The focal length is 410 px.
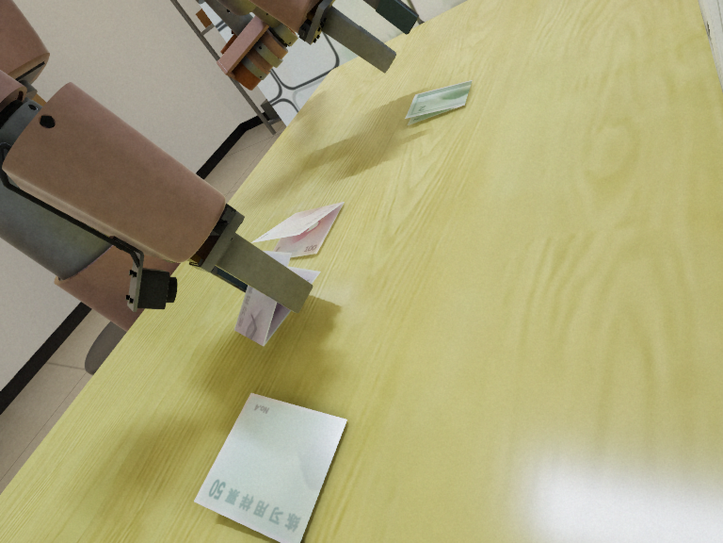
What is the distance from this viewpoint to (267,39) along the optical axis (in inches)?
26.02

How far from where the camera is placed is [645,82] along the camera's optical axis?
302 mm

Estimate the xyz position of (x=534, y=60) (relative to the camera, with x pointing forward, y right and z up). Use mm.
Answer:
(416, 177, 216)

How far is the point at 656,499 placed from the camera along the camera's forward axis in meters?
0.147

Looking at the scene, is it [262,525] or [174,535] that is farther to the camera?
[174,535]

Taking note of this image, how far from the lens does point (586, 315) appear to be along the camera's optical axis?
0.679ft

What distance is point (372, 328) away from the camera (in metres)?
0.283

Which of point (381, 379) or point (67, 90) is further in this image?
point (381, 379)

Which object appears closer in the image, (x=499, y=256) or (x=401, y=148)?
(x=499, y=256)

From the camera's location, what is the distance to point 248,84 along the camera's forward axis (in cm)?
70.3

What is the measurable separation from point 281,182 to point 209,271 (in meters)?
0.372

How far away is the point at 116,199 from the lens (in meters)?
0.184

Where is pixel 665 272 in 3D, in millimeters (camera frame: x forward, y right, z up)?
(200, 149, -1)

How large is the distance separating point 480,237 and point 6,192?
537 mm

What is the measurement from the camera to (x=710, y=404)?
15.7 cm

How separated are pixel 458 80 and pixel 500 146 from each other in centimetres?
18.2

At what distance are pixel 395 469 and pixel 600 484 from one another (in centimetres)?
9.1
